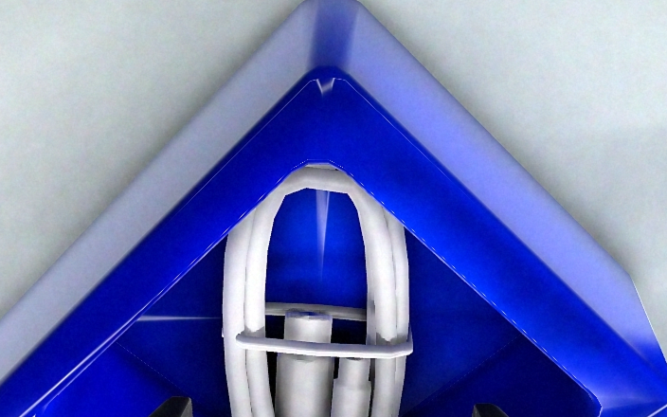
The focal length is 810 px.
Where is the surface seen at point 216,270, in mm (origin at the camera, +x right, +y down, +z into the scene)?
(-21, 11, 143)

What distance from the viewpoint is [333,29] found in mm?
109

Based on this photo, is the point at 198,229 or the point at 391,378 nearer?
the point at 198,229

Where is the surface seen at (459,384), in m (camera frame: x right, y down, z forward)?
(0.024, 0.033, 0.153)

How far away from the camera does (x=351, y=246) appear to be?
0.141 meters

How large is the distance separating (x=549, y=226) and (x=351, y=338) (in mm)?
44

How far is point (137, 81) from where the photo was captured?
0.432 ft

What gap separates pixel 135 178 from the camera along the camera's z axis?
0.138 metres

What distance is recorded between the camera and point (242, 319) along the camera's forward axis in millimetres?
136

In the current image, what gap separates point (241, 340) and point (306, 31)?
2.12 inches

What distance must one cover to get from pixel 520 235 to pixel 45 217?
0.084 meters

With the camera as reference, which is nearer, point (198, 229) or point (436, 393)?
point (198, 229)

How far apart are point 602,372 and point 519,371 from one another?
2.6 cm

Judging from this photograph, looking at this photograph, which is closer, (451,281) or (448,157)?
(448,157)

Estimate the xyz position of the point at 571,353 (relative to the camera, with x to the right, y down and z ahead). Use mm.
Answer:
(35, 21, 117)

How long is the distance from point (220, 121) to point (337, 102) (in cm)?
2.4

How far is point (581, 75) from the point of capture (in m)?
0.130

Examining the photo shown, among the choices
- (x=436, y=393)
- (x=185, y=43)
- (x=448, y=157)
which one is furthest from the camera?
(x=436, y=393)

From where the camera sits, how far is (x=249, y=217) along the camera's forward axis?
127 millimetres

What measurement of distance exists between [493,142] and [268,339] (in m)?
0.050

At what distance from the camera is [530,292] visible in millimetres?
112

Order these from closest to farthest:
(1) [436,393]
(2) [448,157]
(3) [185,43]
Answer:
(2) [448,157]
(3) [185,43]
(1) [436,393]

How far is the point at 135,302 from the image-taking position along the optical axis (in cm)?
11.4
